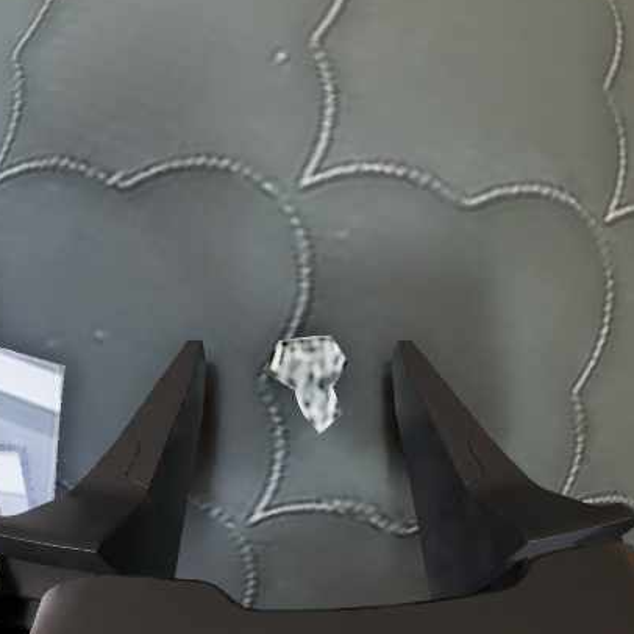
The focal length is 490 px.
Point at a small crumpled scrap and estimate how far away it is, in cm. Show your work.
Pixel: (306, 359)
Edges: (285, 340), (337, 400)
Apparent span = √((337 − 285)² + (400 − 340)²) = 79 px
Real span ≈ 2.6 cm
Depth = focal length × real span / apparent span = 490 × 2.6 / 79 = 16.1 cm
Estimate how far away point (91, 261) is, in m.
0.159
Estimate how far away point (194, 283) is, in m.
0.158
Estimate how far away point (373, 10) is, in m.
0.154
